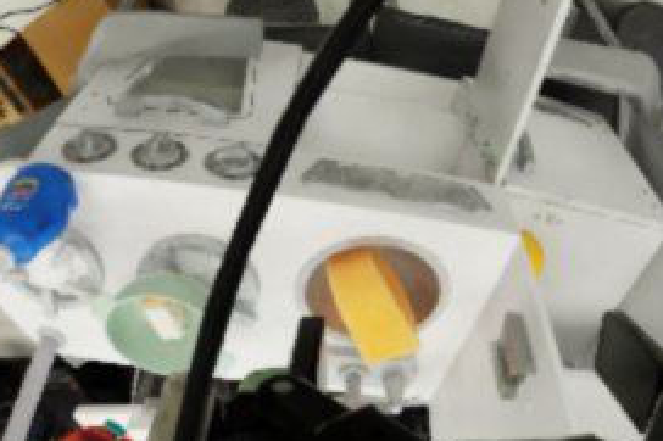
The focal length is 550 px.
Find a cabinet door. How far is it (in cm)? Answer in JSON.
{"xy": [537, 18], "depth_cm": 47.6}
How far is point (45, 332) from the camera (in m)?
0.622
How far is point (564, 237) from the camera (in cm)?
62.1
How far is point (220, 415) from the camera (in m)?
0.109
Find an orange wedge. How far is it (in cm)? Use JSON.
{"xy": [361, 300], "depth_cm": 51.1}
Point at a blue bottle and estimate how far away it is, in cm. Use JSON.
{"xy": [37, 222], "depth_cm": 40.4}
